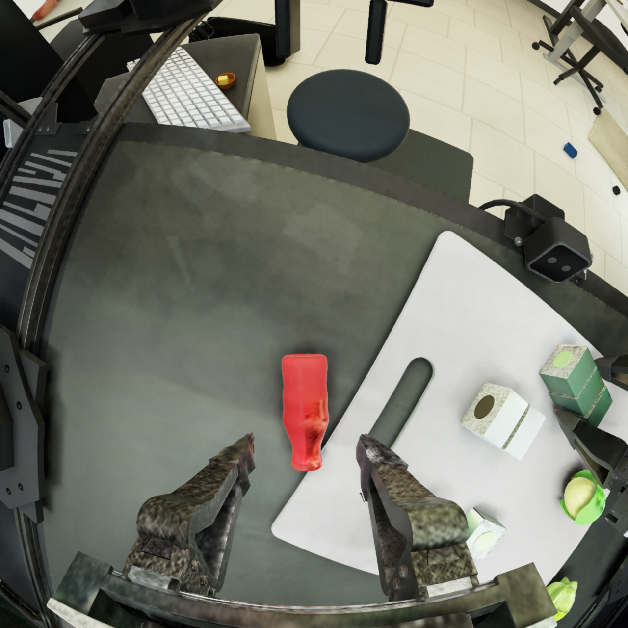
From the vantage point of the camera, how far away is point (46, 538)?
0.19m

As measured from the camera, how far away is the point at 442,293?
0.21 m

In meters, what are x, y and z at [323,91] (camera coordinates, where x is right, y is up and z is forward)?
(0.020, 0.476, 0.537)

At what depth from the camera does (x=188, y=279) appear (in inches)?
8.46

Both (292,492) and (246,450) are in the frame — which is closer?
(246,450)

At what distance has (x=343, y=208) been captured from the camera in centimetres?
21.9

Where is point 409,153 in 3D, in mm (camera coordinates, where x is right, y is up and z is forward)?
(364, 610, 1020)

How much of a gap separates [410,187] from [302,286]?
4.64 inches

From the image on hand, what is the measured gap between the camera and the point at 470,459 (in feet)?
0.65

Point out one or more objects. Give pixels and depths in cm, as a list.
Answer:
- green block (564, 369): 17.7 cm
- white block (507, 409): 16.7 cm
- red bottle (303, 370): 18.0 cm
- toy corn (589, 516): 15.3 cm

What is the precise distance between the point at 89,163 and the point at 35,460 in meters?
0.28

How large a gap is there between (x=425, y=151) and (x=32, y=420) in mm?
1298

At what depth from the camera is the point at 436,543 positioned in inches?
2.77

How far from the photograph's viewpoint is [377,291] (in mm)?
215

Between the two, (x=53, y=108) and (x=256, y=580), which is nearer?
(x=256, y=580)

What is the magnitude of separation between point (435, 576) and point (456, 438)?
15.8 centimetres

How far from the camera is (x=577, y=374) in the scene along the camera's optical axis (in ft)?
0.55

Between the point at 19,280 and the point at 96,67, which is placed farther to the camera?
the point at 96,67
